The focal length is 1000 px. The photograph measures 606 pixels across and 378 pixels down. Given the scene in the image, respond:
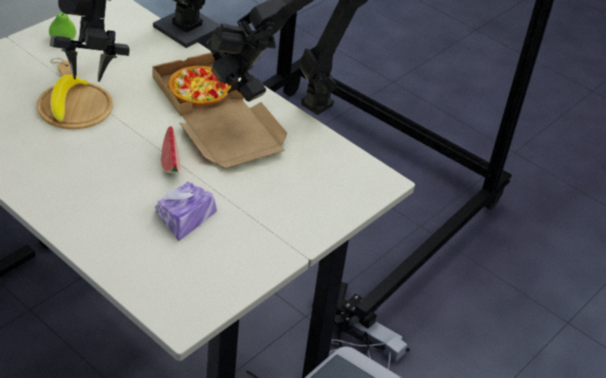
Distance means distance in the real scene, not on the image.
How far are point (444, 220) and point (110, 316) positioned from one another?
1215 millimetres

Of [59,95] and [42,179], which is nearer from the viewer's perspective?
[42,179]

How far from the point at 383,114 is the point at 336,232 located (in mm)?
1491

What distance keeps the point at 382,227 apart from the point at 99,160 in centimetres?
131.8

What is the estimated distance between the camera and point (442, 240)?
3257mm

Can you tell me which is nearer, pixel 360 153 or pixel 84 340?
pixel 360 153

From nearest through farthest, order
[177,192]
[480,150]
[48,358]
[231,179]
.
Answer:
[177,192], [231,179], [48,358], [480,150]

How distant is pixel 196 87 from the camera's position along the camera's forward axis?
264.2 centimetres

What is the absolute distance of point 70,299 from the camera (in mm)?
3105

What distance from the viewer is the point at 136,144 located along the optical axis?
8.132 feet

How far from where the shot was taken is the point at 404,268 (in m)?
3.144

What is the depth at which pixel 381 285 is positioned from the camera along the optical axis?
3.083m

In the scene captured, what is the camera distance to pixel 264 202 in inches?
93.11

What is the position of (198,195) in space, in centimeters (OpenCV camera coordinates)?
(-24.0, 1.5, 229.6)

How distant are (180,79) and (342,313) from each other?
0.910m

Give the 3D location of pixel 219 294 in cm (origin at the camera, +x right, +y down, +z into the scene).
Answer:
(-17.8, 22.5, 214.0)

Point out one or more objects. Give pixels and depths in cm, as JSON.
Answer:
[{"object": "red watermelon slice", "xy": [168, 158], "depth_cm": 238.8}, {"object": "yellow banana", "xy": [59, 98], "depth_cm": 251.2}, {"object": "power strip", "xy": [382, 338], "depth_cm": 306.5}, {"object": "brown pizza box", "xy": [256, 131], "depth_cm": 255.0}]

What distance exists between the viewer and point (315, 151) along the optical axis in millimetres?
2522
